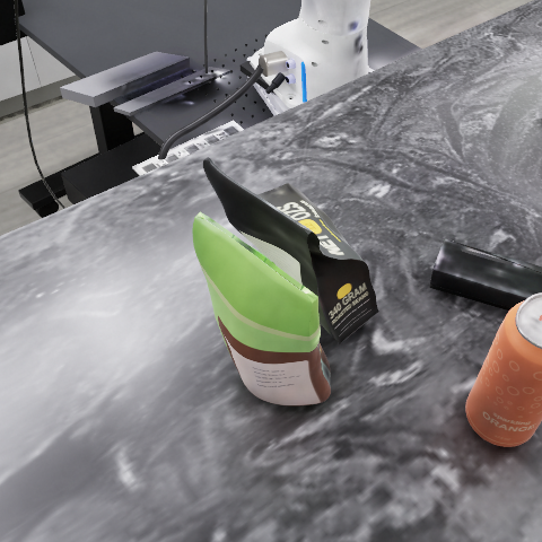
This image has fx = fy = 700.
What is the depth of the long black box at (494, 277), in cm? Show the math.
Physical size ~ 5.5 cm
Opposite edges: (486, 304), (501, 255)
Apparent size = sqrt((501 - 486)**2 + (304 - 255)**2) = 51 px
Distance = focal length * physical size / apparent size = 700 * 5.5 / 51 = 75.5 cm
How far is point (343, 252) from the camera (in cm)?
59.7
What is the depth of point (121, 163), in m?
1.883
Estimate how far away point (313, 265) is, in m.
0.590
